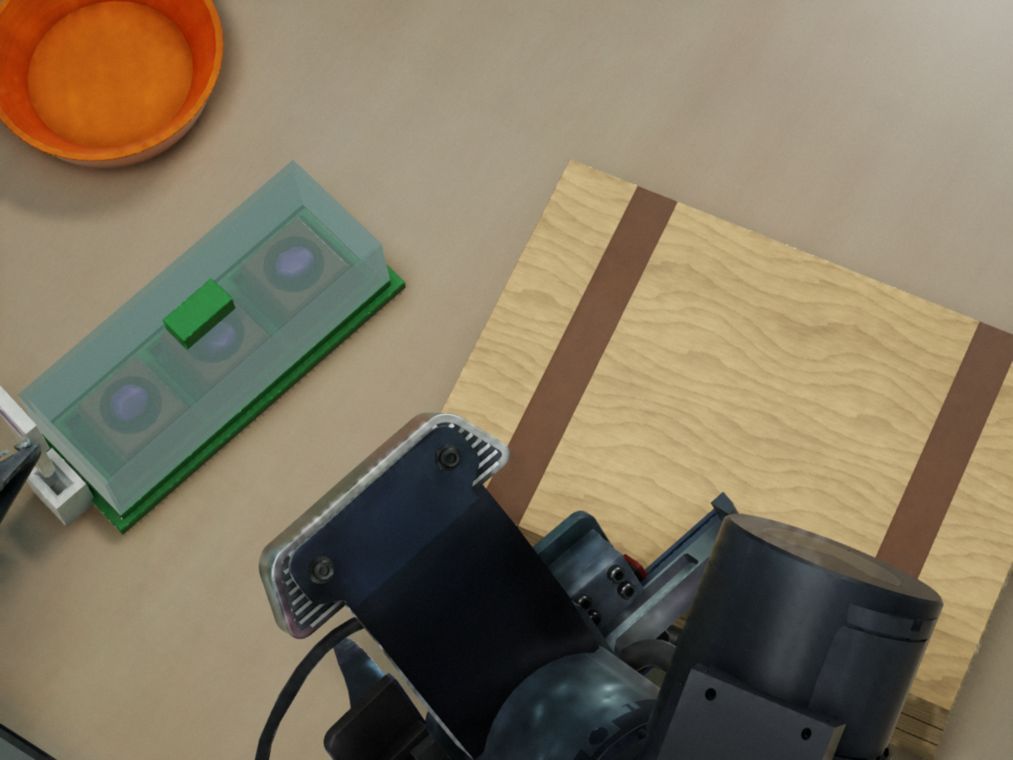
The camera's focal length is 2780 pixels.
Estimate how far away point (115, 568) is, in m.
1.03
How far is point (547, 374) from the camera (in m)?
0.98
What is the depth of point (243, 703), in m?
1.01
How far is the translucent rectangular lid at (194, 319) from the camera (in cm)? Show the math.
Actual size ≈ 6.1 cm
Endpoints: (156, 276), (262, 397)
Size in the image = √((262 - 156)² + (397 - 276)²) = 161 px
Depth = focal length · actual size / size in the image = 2780 · 6.1 / 161 = 105.3 cm
